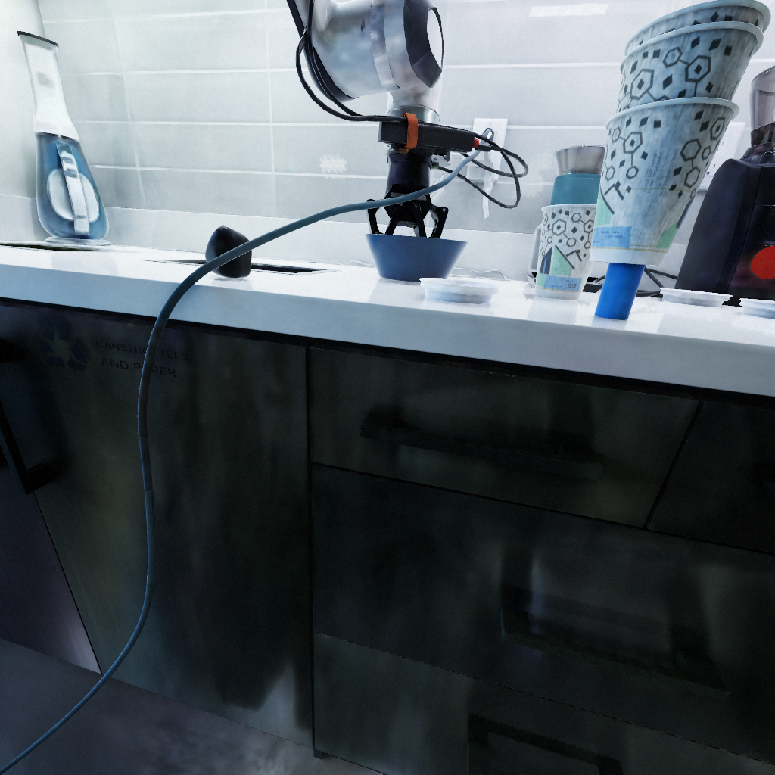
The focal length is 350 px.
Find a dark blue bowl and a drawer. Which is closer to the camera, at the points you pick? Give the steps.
Dark blue bowl: pixel (412, 263), depth ≈ 53.8 cm
Drawer: pixel (414, 407), depth ≈ 35.4 cm
Depths: 35.4 < 53.8
Closer to the camera: drawer
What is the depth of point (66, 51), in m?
0.88
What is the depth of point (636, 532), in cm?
34.9
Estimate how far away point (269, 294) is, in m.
0.34
